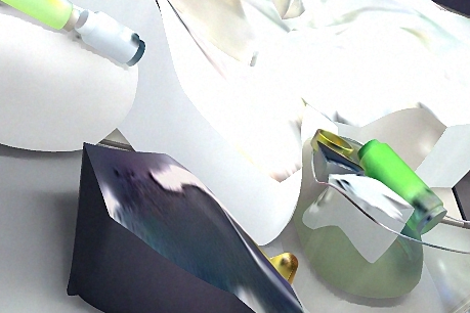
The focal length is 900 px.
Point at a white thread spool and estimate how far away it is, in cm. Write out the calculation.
Position in the image: (116, 36)
Edge pixels: (101, 51), (118, 22)
Size in pixels = sqrt((118 - 101)^2 + (51 - 22)^2) = 34 px
Physical size: about 3.5 cm
Distance = focal length * physical size / size in pixels = 900 * 3.5 / 34 = 92.6 cm
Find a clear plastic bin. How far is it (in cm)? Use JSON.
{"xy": [408, 299], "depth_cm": 103.1}
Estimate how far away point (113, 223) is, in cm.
84.8
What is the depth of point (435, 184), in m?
1.327
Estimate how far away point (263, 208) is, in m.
1.024
